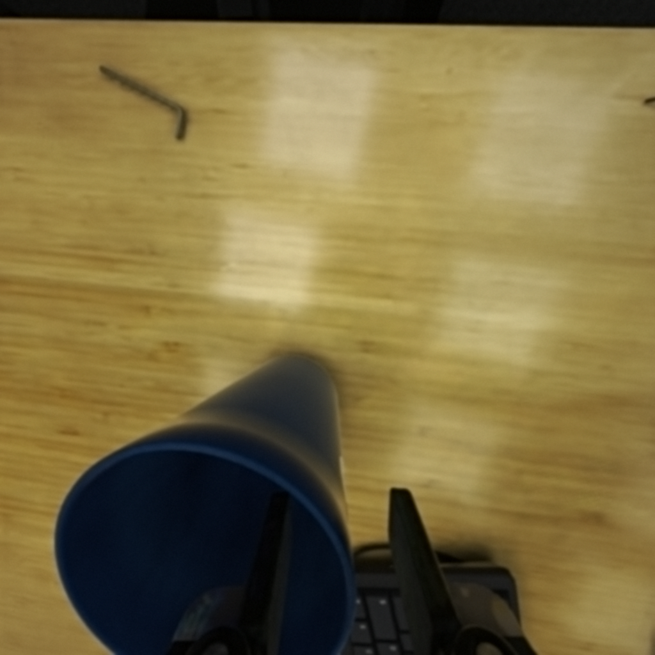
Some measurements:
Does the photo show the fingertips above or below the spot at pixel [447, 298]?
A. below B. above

A.

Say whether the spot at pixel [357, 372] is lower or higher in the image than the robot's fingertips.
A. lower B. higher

B.

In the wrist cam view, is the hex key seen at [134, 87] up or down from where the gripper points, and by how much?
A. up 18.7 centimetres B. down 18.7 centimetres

A.

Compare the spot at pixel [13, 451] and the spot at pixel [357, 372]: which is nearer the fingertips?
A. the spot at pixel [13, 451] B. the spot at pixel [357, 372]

B.

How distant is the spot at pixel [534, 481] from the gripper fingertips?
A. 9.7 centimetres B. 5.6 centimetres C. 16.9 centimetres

C.

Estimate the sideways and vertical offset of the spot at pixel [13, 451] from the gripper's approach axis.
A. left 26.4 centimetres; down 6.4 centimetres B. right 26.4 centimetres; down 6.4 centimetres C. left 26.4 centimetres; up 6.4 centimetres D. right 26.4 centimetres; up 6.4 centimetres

A.

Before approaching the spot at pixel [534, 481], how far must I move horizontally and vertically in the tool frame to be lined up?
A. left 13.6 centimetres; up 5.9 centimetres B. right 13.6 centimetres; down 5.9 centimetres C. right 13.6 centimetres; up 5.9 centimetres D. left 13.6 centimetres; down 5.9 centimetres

B.

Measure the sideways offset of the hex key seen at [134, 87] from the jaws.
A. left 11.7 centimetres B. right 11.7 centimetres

A.

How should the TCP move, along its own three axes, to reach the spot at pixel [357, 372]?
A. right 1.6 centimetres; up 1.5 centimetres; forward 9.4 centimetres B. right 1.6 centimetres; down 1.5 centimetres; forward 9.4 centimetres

A.

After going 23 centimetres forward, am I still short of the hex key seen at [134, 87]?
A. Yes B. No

B.

